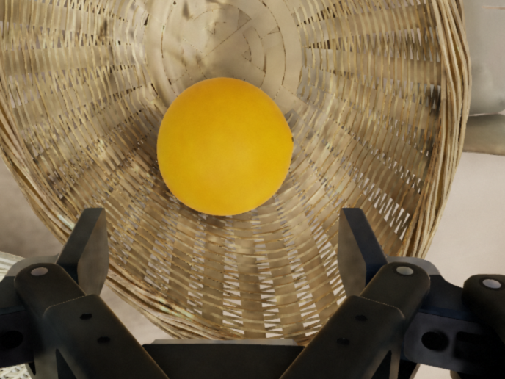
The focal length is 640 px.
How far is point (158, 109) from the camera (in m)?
0.288
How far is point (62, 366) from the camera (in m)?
0.130
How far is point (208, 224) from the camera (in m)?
0.288
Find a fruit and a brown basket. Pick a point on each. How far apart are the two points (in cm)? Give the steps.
Fruit: at (227, 145), depth ≈ 24.2 cm
Brown basket: at (202, 49), depth ≈ 28.1 cm
Gap in the image plane ≈ 4.5 cm
Depth gap = 28.1 − 24.2 = 3.9 cm
Total distance = √(gap in the image plane² + depth gap²) = √(4.5² + 3.9²) = 6.0 cm
